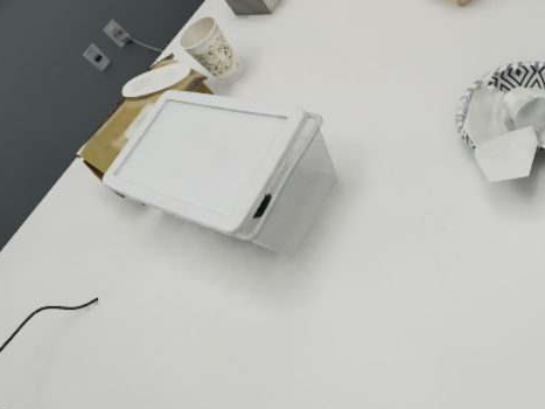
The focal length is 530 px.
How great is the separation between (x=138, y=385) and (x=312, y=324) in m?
0.285

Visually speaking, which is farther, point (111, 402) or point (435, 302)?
point (111, 402)

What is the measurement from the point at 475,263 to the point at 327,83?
431mm

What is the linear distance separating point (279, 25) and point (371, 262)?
0.605 m

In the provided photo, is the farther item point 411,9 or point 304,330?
point 411,9

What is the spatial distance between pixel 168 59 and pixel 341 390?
2.415 ft

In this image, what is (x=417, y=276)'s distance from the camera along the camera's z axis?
0.646 metres

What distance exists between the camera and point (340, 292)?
0.691m

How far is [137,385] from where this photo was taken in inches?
31.13

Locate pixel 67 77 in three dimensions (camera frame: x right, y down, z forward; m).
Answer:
(-0.801, -0.497, 2.085)

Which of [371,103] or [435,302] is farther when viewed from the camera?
[371,103]

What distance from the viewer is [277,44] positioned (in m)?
1.049

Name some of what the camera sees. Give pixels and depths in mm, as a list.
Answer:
- napkin (491, 127): 664 mm

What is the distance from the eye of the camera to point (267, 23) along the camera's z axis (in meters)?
1.106

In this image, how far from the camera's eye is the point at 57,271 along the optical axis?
1.035 meters

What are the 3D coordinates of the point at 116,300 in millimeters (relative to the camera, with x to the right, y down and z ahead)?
(-260, 159, 907)

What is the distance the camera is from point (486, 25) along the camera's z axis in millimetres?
791

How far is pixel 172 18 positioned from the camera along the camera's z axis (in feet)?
7.549
